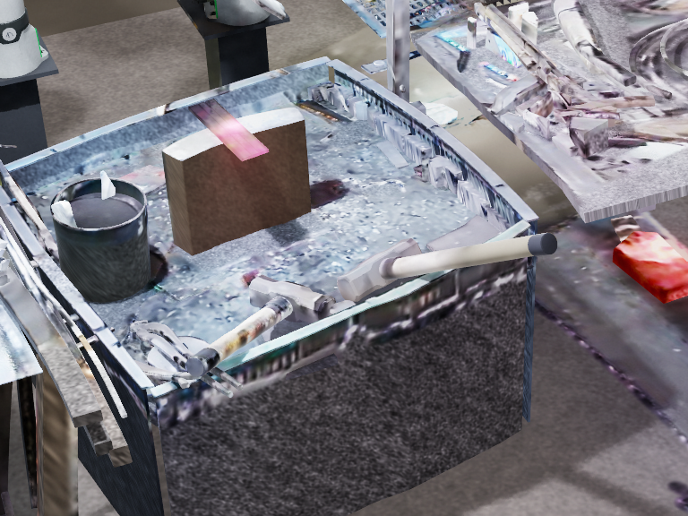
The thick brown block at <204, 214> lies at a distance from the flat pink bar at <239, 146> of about 0.19 m.
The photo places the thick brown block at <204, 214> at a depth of 3.60 m.
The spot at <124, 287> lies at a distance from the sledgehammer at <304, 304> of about 0.41 m.
